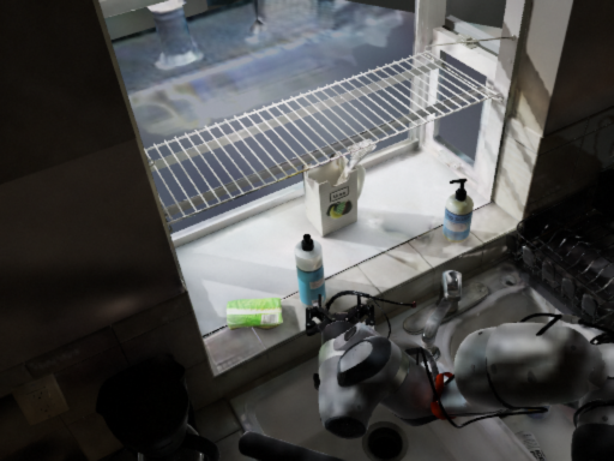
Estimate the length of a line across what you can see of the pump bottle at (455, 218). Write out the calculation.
Real span ≈ 6.5 cm
Opposite edges: (443, 217), (471, 220)
Span in pixels = sqrt((471 - 443)^2 + (220 - 217)^2) = 28 px
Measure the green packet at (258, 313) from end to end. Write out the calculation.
Real span ≈ 12.9 cm
Opposite edges: (226, 313), (281, 313)
Span in pixels = 281 - 226 = 55 px
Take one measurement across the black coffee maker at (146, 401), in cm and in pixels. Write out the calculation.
Real span ≈ 17.7 cm
Opposite edges: (128, 367), (173, 451)
Span in pixels = sqrt((173 - 128)^2 + (451 - 367)^2) = 95 px
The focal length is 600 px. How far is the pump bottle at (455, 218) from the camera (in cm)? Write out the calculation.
Distance from the camera = focal length * real span / span in pixels = 600 * 6.5 / 28 = 139.3 cm
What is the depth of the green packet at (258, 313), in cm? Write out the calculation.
Distance from the camera = focal length * real span / span in pixels = 600 * 12.9 / 55 = 140.7 cm
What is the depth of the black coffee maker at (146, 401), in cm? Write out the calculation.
Distance from the camera = focal length * real span / span in pixels = 600 * 17.7 / 95 = 111.8 cm
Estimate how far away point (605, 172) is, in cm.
159.5
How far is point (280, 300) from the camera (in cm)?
141.2
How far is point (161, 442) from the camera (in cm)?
102.2
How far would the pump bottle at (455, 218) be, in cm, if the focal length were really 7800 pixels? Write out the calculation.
Distance from the camera = focal length * real span / span in pixels = 7800 * 6.5 / 28 = 1810.7 cm
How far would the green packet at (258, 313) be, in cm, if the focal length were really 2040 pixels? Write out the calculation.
Distance from the camera = focal length * real span / span in pixels = 2040 * 12.9 / 55 = 478.5 cm
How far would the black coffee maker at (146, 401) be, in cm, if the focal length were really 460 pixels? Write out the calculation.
Distance from the camera = focal length * real span / span in pixels = 460 * 17.7 / 95 = 85.7 cm
